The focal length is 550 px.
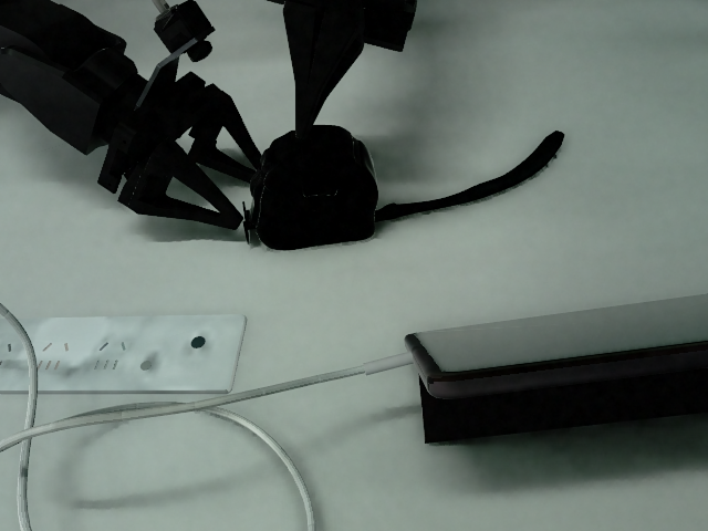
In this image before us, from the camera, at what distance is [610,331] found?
25.4 cm

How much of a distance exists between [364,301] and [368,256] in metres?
0.042

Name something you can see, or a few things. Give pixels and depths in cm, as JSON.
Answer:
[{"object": "white power strip", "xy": [148, 344], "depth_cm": 37.3}, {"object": "white plug", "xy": [392, 364], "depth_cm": 28.0}, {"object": "white charging cable", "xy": [47, 428], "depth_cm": 23.5}, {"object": "black tablet", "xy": [624, 373], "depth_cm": 20.2}, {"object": "black tape measure", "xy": [336, 180], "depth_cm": 37.2}]

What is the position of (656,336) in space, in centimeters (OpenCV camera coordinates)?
(12.4, 2.9, 22.7)

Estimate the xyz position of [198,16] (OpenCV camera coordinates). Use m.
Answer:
(-0.102, -0.163, 0.362)

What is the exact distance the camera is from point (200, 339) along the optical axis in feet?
1.218

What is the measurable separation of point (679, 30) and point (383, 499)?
1.840ft

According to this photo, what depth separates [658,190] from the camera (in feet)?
1.390

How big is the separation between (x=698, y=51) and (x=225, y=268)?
50.0 centimetres

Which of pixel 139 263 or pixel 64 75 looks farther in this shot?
pixel 139 263

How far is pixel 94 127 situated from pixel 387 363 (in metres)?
0.275

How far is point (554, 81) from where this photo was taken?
534 millimetres

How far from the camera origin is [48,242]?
1.498ft

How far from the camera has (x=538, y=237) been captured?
0.405 meters

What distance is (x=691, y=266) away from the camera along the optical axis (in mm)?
374

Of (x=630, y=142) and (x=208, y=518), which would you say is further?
(x=630, y=142)

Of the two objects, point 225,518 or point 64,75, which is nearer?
point 225,518

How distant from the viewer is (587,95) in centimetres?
51.4
